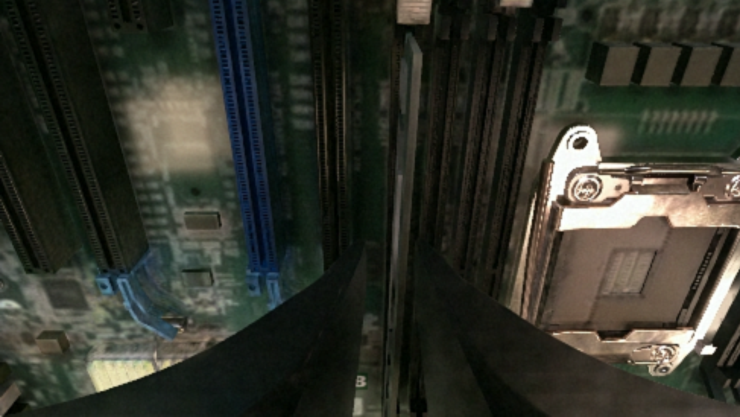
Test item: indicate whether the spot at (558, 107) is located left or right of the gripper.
right
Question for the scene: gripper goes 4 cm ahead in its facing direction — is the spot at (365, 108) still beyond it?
No.
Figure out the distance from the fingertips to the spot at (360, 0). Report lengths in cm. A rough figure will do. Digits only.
7
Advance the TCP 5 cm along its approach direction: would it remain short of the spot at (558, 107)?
No.
